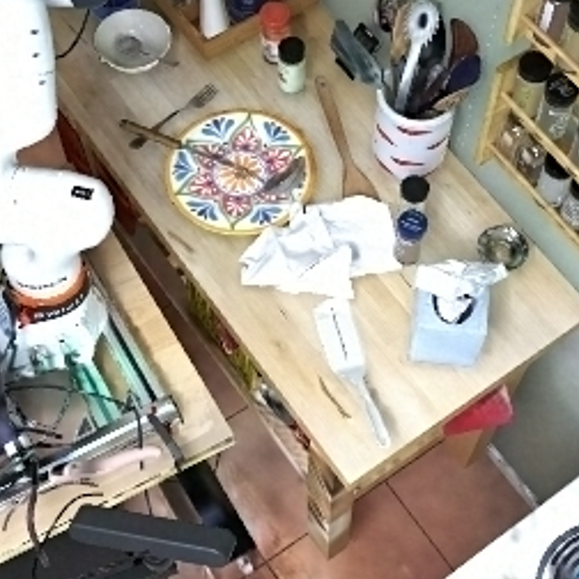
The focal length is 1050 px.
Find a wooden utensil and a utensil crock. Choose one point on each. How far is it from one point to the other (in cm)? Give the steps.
Wooden utensil: pixel (357, 187), depth ~ 188.5 cm
Utensil crock: pixel (400, 136), depth ~ 178.8 cm
Difference in the image plane ~ 10.5 cm
Depth difference = 188.5 - 178.8 = 9.7 cm
Straight-line distance = sqrt(difference in the image plane**2 + depth difference**2) = sqrt(10.5**2 + 9.7**2) = 14.3 cm
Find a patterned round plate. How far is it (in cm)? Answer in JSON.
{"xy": [196, 178], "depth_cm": 187.1}
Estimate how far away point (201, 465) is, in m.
2.495
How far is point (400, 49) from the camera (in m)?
1.756
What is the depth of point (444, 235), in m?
1.863
